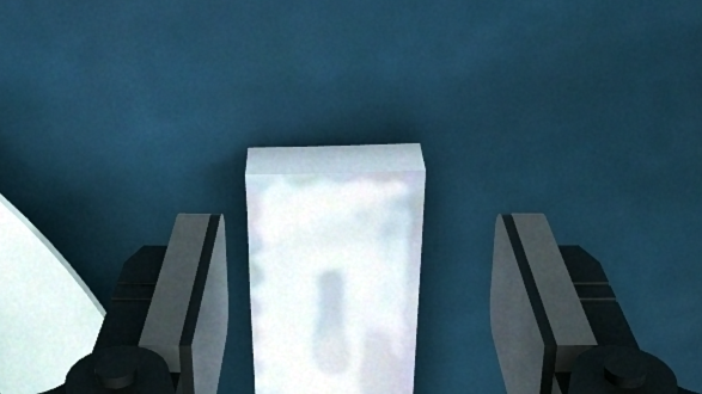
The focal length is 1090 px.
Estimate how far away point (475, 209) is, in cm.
20.2
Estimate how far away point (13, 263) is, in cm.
18.8
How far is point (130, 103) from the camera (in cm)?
19.3
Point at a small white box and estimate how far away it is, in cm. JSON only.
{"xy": [345, 202], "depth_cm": 18.9}
